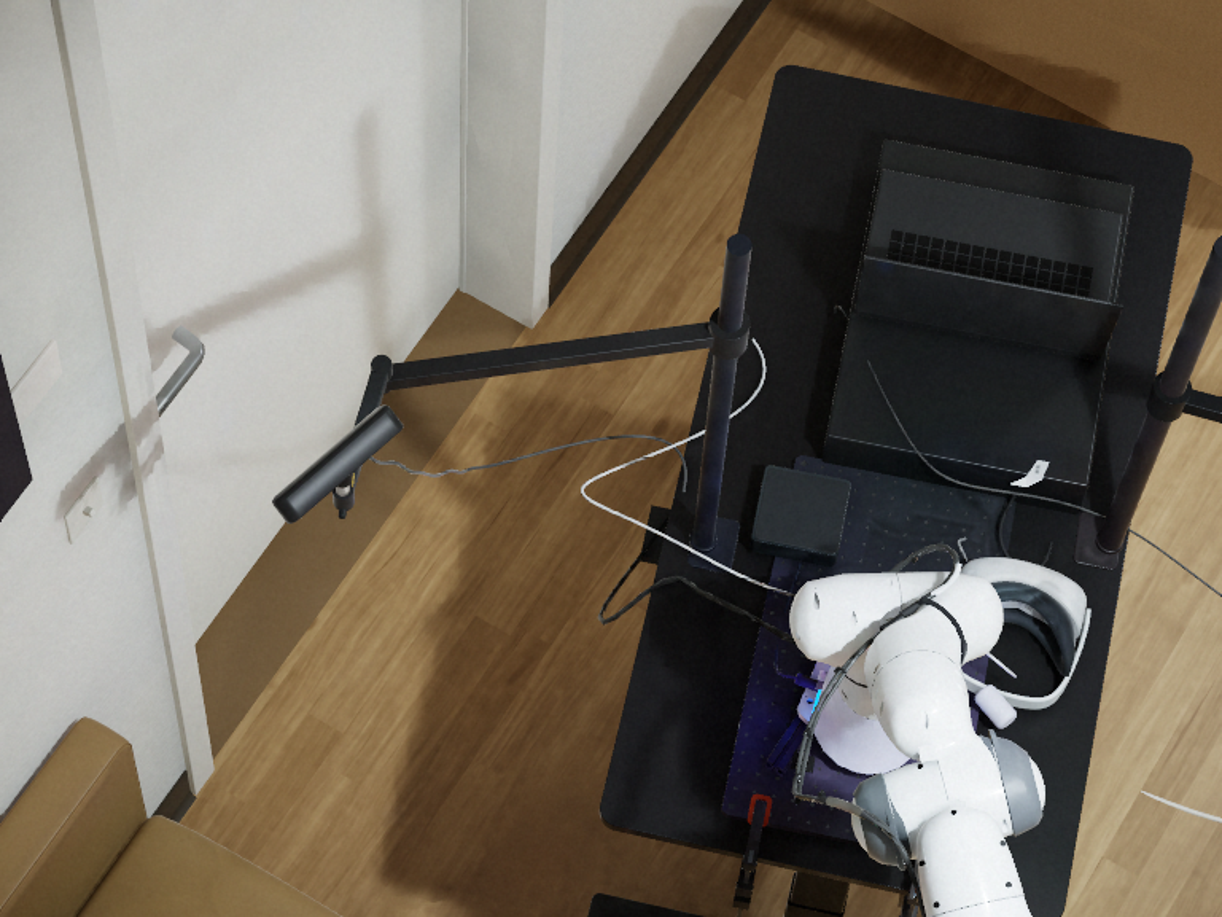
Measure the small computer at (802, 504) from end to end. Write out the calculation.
Actual span ≈ 12.1 cm
Endpoints: (791, 560), (809, 473)
Span in the image = √((809 − 791)² + (560 − 473)²) = 89 px
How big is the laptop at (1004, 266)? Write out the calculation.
Actual span ≈ 33.9 cm
Endpoints: (867, 241), (1111, 287)
Span in the image = √((1111 − 867)² + (287 − 241)²) = 248 px
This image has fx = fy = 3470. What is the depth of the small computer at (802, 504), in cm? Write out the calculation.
Depth = focal length × actual span / span in the image = 3470 × 12.1 / 89 = 471.8 cm
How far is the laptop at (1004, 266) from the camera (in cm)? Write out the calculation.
Depth = focal length × actual span / span in the image = 3470 × 33.9 / 248 = 474.3 cm
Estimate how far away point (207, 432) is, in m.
4.89
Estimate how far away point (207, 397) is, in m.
4.81
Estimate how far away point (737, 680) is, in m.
4.56
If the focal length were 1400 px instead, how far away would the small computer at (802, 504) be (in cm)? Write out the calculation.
Depth = focal length × actual span / span in the image = 1400 × 12.1 / 89 = 190.3 cm
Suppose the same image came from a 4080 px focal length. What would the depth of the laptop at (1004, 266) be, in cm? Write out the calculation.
Depth = focal length × actual span / span in the image = 4080 × 33.9 / 248 = 557.7 cm
